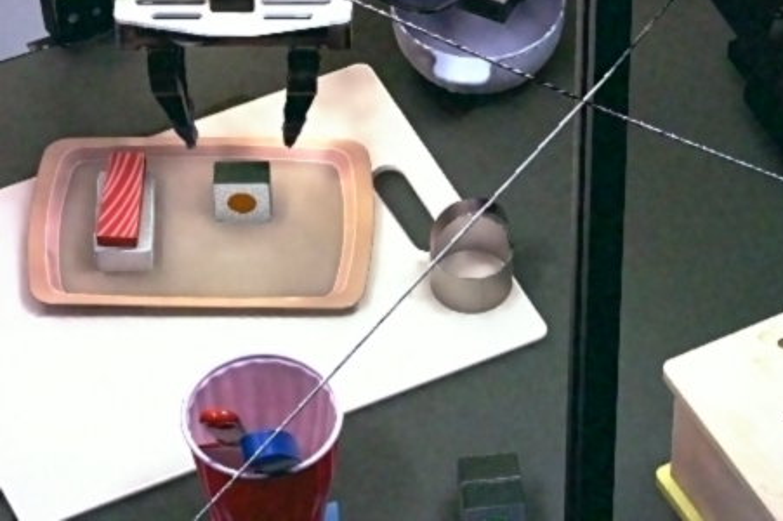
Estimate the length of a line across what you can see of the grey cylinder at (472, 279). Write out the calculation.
Actual size ≈ 6.1 cm
Opposite edges: (447, 307), (512, 237)
Size in pixels = sqrt((512 - 447)^2 + (307 - 237)^2) = 96 px
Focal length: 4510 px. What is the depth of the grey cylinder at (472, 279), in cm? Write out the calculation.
Distance = focal length * actual size / size in pixels = 4510 * 6.1 / 96 = 286.6 cm
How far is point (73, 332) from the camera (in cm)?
290.1
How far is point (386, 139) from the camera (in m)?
3.02
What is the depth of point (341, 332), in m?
2.90
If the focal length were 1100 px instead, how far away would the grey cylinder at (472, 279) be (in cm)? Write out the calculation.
Distance = focal length * actual size / size in pixels = 1100 * 6.1 / 96 = 69.9 cm
